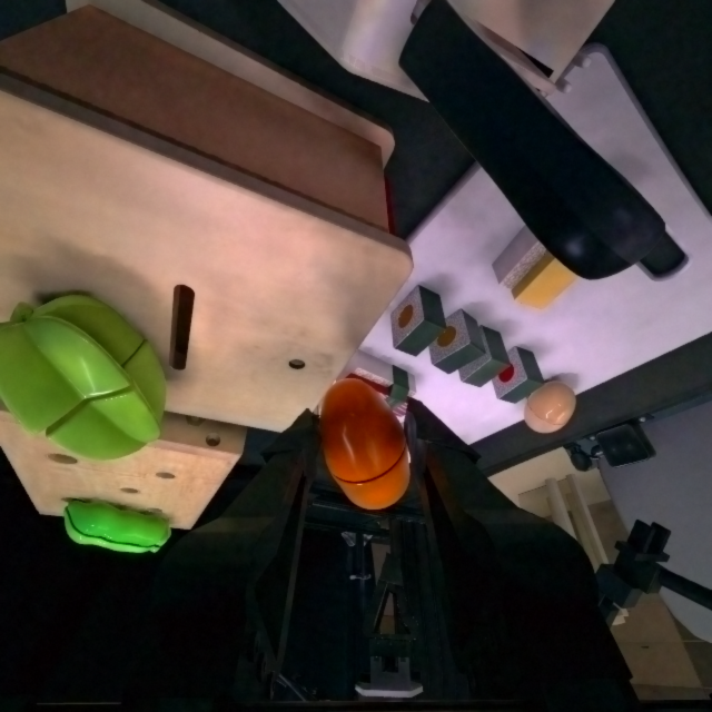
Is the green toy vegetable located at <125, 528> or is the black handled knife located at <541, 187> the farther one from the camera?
The green toy vegetable
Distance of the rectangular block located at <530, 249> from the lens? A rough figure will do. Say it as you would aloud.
Nine inches
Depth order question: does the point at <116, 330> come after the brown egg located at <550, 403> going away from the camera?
No
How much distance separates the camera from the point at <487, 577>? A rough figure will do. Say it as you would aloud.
Four inches
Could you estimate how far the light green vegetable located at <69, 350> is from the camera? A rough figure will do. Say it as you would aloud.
Five inches
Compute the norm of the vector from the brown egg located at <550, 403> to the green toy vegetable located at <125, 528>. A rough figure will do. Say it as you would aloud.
Fifteen inches
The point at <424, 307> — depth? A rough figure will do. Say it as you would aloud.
Ten inches
